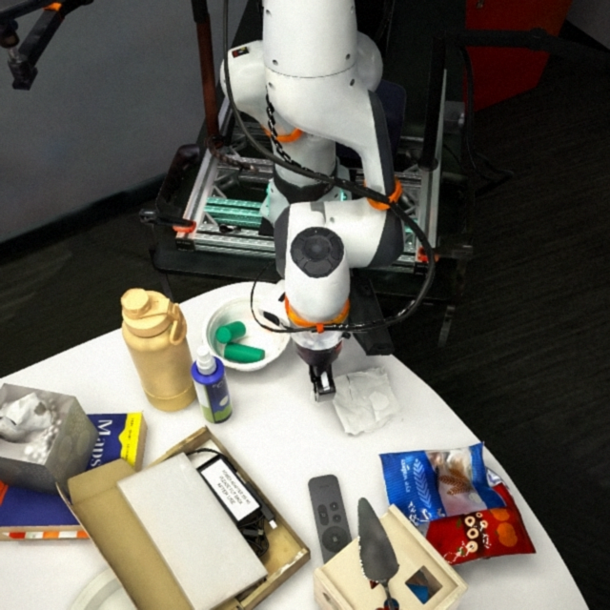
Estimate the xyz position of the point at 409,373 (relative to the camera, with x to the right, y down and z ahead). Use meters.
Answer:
(0.182, 0.119, 1.231)

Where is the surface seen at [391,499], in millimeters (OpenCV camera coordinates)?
(123, 279, 1011)

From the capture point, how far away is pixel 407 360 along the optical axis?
7.067 feet

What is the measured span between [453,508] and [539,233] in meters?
1.649

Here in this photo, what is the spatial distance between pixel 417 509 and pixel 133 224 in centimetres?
178.9

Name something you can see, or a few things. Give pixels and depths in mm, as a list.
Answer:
- white rectangular slab (209, 553): 991 mm
- wooden shape sorter cube (446, 582): 896 mm
- green cylinder (236, 327): 1243 mm
- brown cardboard box (141, 572): 955 mm
- blue chip bag (415, 495): 1019 mm

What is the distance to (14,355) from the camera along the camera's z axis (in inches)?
86.42

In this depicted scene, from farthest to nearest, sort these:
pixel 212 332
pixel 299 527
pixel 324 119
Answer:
pixel 212 332 > pixel 299 527 > pixel 324 119

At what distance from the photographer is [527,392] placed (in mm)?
2081

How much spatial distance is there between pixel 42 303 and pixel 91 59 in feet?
2.593

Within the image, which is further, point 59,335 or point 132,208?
point 132,208

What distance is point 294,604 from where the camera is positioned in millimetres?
1008

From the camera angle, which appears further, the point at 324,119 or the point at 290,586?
the point at 290,586

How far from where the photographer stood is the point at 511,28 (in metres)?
2.546

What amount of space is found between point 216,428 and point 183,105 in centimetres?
150.0

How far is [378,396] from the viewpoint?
3.942 feet

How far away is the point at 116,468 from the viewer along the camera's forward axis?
3.498 feet

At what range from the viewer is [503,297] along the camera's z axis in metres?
2.288
